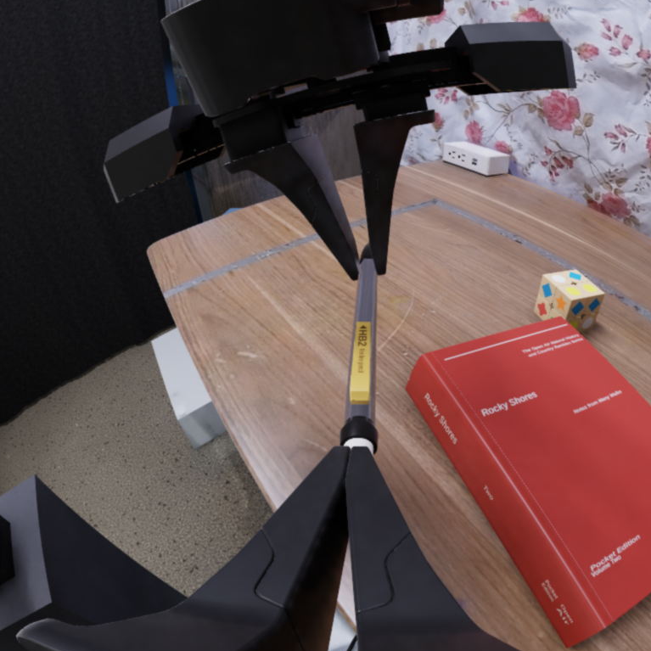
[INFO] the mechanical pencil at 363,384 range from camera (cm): 11.2
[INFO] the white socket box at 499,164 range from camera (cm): 78.4
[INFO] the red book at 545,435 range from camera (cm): 24.2
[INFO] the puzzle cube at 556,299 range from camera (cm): 36.5
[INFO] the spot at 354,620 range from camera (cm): 19.9
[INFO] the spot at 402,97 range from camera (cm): 13.8
